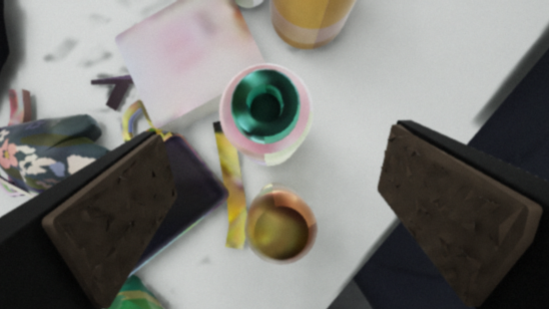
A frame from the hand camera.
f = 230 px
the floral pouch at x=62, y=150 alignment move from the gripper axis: left by 172 millimetres and down by 39 millimetres
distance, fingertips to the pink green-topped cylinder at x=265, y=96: 47 millimetres
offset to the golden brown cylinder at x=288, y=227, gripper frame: right by 7 millimetres, down by 37 millimetres and forward by 9 millimetres
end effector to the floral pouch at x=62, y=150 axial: 103 millimetres
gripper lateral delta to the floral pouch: left by 172 millimetres
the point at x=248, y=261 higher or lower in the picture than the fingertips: lower
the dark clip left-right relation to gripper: left
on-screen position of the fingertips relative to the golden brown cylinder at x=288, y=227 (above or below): above
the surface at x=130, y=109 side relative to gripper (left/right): left
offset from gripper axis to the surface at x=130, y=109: left by 125 millimetres and down by 13 millimetres
